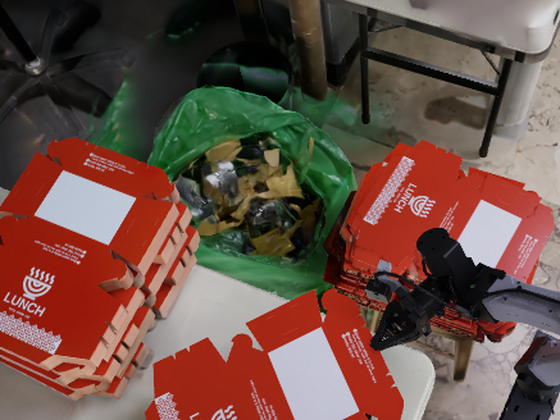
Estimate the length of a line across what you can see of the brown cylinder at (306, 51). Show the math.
Physical size ≈ 8.7 cm
Edge pixels: (296, 53), (324, 50)
Size in pixels = √((324 − 296)² + (53 − 50)²) = 28 px
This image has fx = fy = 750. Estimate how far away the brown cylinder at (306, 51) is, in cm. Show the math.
Depth = focal length × physical size / size in pixels = 750 × 8.7 / 28 = 233.0 cm
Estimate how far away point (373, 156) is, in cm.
245.1
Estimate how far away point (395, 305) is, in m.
1.250
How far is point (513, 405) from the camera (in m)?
1.367
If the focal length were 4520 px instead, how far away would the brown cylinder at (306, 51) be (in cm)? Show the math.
Depth = focal length × physical size / size in pixels = 4520 × 8.7 / 28 = 1404.4 cm
